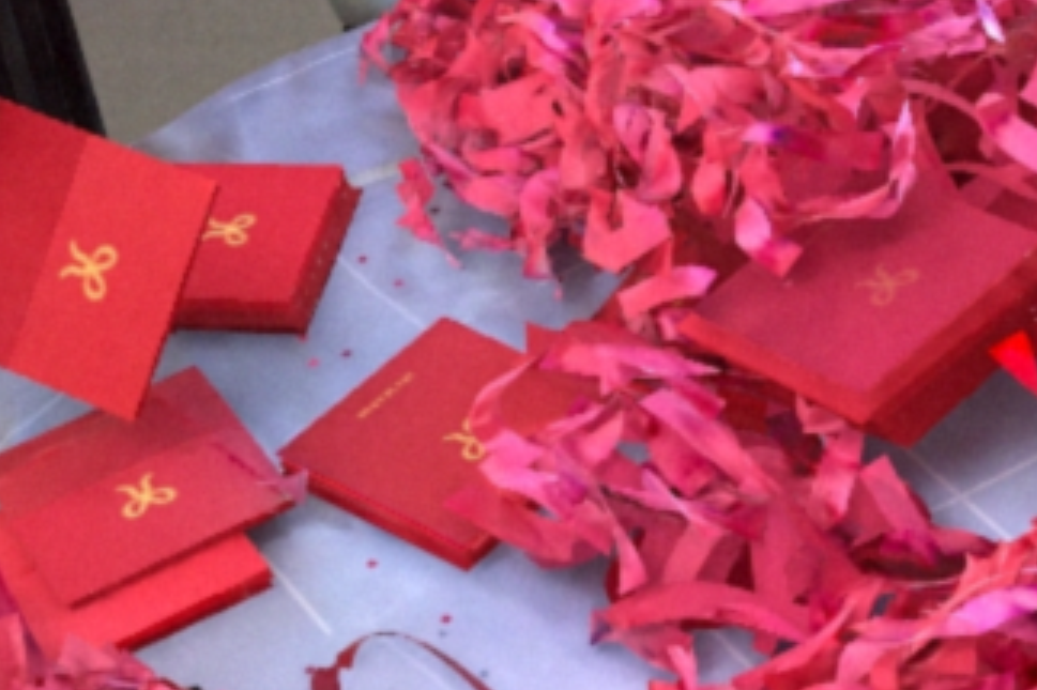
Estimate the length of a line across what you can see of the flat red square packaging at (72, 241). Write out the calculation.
Real size ≈ 13.8 cm
Opposite edges: (25, 376), (108, 141)
Apparent size = √((108 − 25)² + (376 − 141)²) = 249 px
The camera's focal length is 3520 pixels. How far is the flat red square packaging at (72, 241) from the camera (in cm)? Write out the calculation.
Distance = focal length × real size ÷ apparent size = 3520 × 13.8 ÷ 249 = 195.1 cm
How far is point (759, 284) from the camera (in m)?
1.91
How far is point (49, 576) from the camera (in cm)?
189.5
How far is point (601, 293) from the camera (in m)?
2.06
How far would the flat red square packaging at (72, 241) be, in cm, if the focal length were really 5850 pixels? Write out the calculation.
Distance = focal length × real size ÷ apparent size = 5850 × 13.8 ÷ 249 = 324.2 cm
